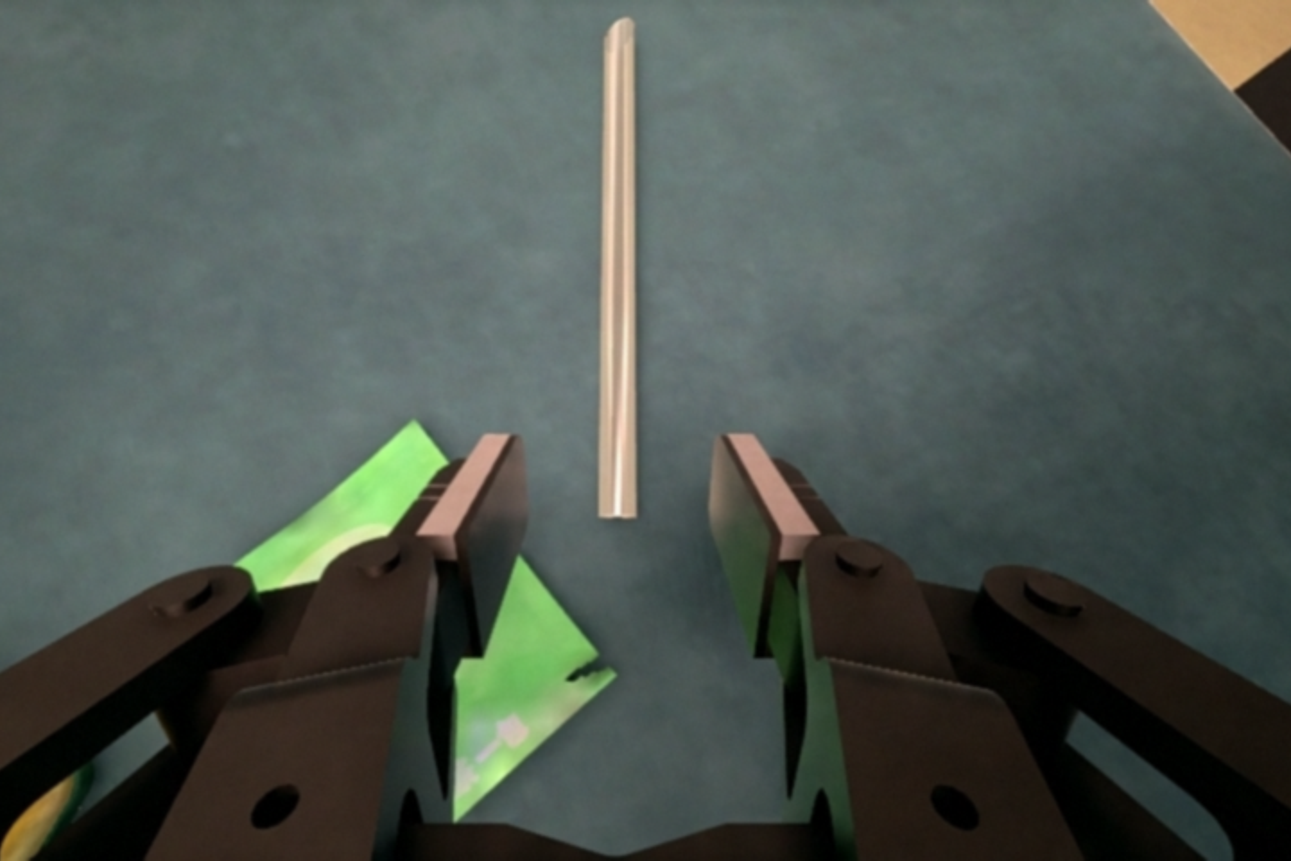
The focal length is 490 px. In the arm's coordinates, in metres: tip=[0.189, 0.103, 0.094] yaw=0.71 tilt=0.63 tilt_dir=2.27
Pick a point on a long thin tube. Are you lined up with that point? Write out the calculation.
Long thin tube: pixel (614, 264)
Where the gripper would land if lowered vertically: (618, 506)
Offset right in the picture ≈ -0.001 m
Offset up in the picture ≈ 0.079 m
Picture right, in the arm's axes = (cos(yaw), sin(yaw)) = (cos(0.71), sin(0.71)) = (0.758, 0.652)
Picture up, in the arm's axes = (-sin(yaw), cos(yaw)) = (-0.652, 0.758)
Move = offset right × picture right + offset up × picture up = -0.001 × (0.758, 0.652) + 0.079 × (-0.652, 0.758) = (-0.052, 0.059) m
New position = tip + move = (0.189, 0.103) + (-0.052, 0.059) = (0.137, 0.162) m
Length of the move = √((-0.052)² + 0.059²) = 0.079 m
Lined up (within 0.02 m)? 0.079 ≥ 0.02, so no
